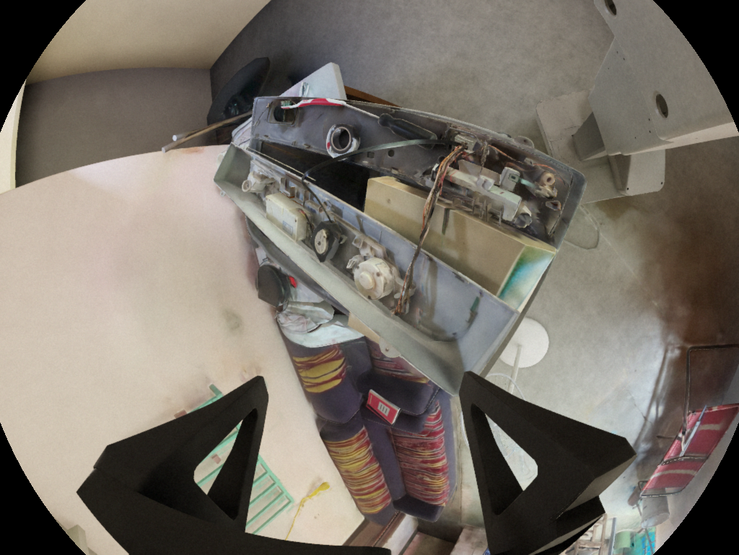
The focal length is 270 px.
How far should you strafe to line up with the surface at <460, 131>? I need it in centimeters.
right by 13.2cm
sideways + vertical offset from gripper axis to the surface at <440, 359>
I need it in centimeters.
right by 8.8cm, down by 11.1cm
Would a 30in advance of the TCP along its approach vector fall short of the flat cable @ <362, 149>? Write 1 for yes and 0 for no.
0
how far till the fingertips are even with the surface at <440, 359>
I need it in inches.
6.2in
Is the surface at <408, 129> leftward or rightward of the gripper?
right
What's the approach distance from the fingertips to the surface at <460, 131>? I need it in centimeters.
28.6cm
